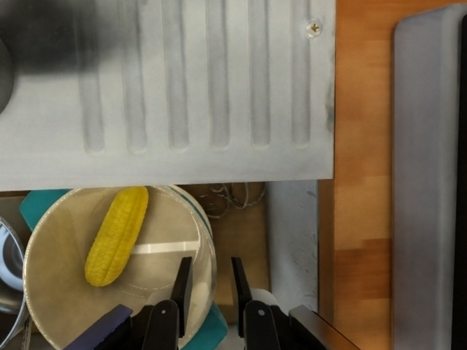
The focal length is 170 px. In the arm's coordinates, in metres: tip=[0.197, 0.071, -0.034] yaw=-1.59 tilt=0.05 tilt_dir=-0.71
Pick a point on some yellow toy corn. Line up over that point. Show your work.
Yellow toy corn: pixel (110, 235)
Spot straight below the gripper: (210, 242)
Offset right in the image ~ -0.080 m
Offset up in the image ~ 0.018 m
Image right, in the arm's axes = (cos(yaw), sin(yaw)) = (cos(-1.59), sin(-1.59)) = (-0.019, -1.000)
Image up, in the arm's axes = (-sin(yaw), cos(yaw)) = (1.000, -0.019)
Move = offset right * image right + offset up * image up = -0.080 * (-0.019, -1.000) + 0.018 * (1.000, -0.019) = (0.020, 0.080) m
New position = tip + move = (0.197, 0.071) + (0.020, 0.080) = (0.217, 0.151) m
Length of the move = sqrt(0.020**2 + 0.080**2) = 0.082 m
Lined up already (within 0.02 m)? 0.082 >= 0.02, so no
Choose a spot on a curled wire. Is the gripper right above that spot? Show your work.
Curled wire: pixel (246, 188)
Spot straight below the gripper: (210, 242)
Offset right in the image ~ 0.035 m
Offset up in the image ~ 0.052 m
Image right, in the arm's axes = (cos(yaw), sin(yaw)) = (cos(-1.59), sin(-1.59)) = (-0.019, -1.000)
Image up, in the arm's axes = (-sin(yaw), cos(yaw)) = (1.000, -0.019)
Move = offset right * image right + offset up * image up = 0.035 * (-0.019, -1.000) + 0.052 * (1.000, -0.019) = (0.051, -0.036) m
New position = tip + move = (0.197, 0.071) + (0.051, -0.036) = (0.248, 0.035) m
Length of the move = sqrt(0.051**2 + (-0.036)**2) = 0.062 m
Lined up (within 0.02 m)? 0.062 >= 0.02, so no
